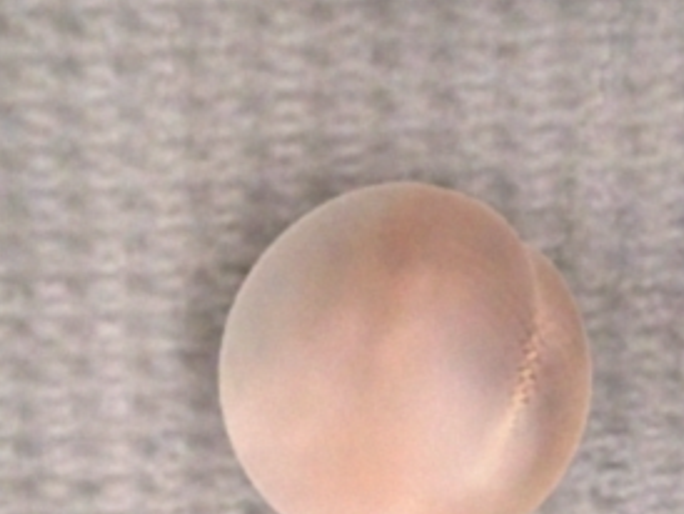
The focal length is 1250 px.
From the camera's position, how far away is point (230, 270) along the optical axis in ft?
0.783

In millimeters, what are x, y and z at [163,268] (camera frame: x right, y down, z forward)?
(-34, 2, 239)

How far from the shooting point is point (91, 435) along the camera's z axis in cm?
24.6

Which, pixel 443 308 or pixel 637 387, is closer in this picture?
pixel 443 308

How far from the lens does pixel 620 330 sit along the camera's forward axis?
23.8cm

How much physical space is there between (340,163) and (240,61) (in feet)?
0.085

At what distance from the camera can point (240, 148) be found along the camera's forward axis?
0.234 meters

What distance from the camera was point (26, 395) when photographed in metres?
0.245

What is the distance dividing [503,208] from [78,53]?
83mm

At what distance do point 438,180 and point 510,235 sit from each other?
0.136ft

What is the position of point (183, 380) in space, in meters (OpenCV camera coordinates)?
(-0.031, 0.024, 0.243)

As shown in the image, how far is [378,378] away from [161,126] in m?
0.077

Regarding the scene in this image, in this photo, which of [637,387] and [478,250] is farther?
[637,387]

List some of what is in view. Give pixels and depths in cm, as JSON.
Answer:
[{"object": "light orange ball", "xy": [385, 343], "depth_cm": 18.2}]

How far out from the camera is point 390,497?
0.611 feet

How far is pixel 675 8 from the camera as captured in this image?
22.6 cm

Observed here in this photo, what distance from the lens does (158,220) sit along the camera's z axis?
23.7 cm
